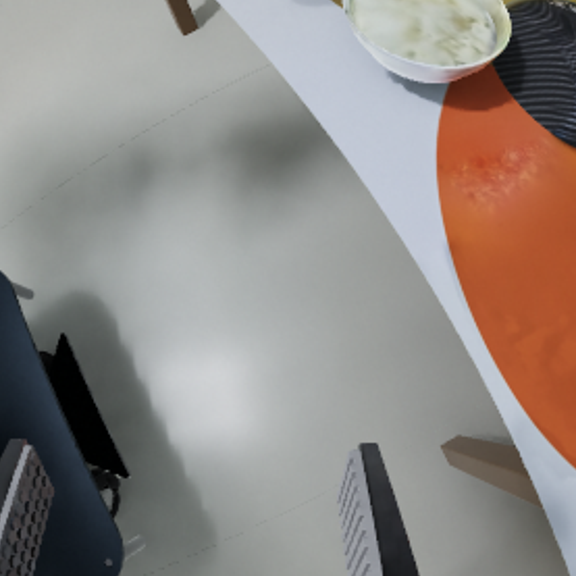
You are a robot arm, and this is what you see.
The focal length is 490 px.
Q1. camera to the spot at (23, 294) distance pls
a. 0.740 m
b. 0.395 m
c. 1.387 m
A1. a.

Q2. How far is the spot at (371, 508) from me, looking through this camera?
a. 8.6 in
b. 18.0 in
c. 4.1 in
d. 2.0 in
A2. c.

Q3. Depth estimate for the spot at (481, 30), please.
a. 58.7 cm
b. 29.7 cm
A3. b.

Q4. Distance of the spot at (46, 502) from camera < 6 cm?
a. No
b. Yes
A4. a.

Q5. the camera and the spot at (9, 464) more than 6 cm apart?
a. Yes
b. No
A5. a.

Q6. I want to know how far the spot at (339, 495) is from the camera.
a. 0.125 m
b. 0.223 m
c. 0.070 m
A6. a.

